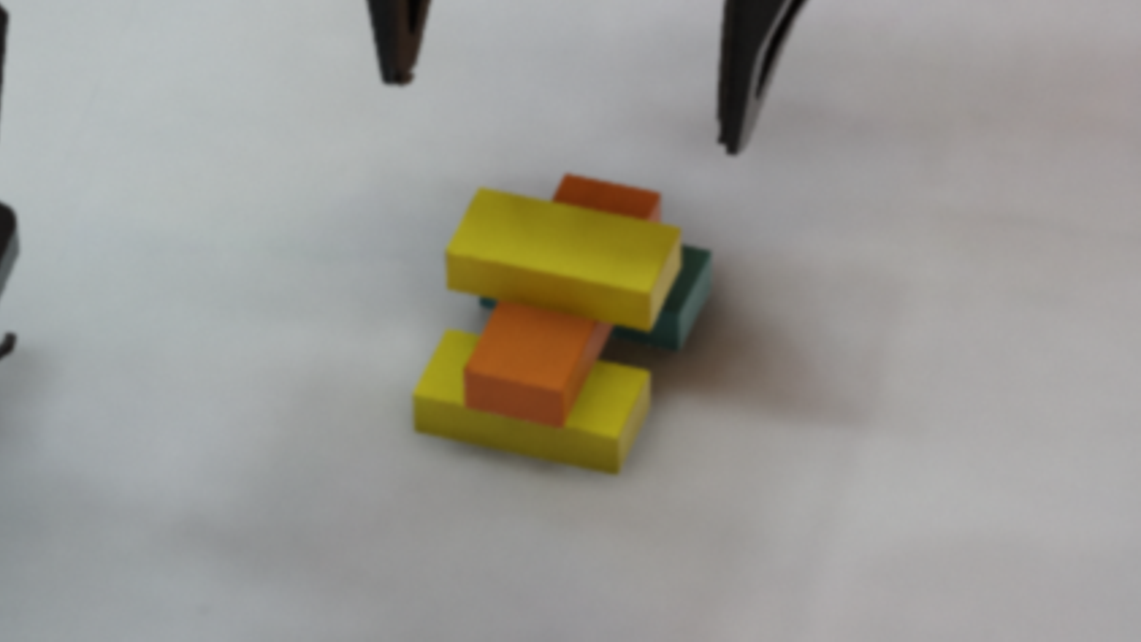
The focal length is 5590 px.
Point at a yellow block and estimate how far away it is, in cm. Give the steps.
Position in the image: (508, 258)
Edge pixels: (452, 236), (674, 281)
Apparent size = √((674 − 452)² + (281 − 236)²) = 227 px
True size ≈ 6.2 cm
Depth = focal length × true size ÷ apparent size = 5590 × 6.2 ÷ 227 = 152.7 cm
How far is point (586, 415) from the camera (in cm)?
152.3
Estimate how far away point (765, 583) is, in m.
1.49
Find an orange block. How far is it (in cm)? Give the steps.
Position in the image: (543, 386)
Edge pixels: (472, 352), (587, 376)
Apparent size = √((587 − 472)² + (376 − 352)²) = 117 px
True size ≈ 3.2 cm
Depth = focal length × true size ÷ apparent size = 5590 × 3.2 ÷ 117 = 152.9 cm
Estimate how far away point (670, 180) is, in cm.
162.4
